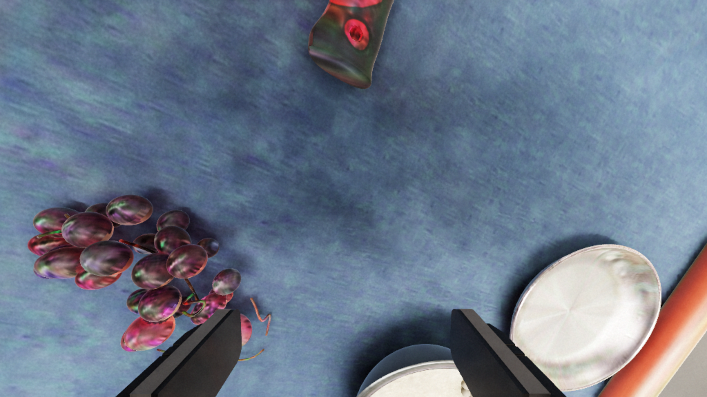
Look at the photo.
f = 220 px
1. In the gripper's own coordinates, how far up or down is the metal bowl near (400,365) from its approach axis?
68 millimeters down.
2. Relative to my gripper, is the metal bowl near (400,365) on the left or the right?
Right.
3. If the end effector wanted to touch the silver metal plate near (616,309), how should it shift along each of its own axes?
244 millimeters to the right; 58 millimeters down; 101 millimeters forward.
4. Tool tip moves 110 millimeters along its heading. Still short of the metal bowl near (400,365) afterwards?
No.
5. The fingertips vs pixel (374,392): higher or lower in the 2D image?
Higher.
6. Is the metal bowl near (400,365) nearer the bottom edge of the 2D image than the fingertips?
Yes.
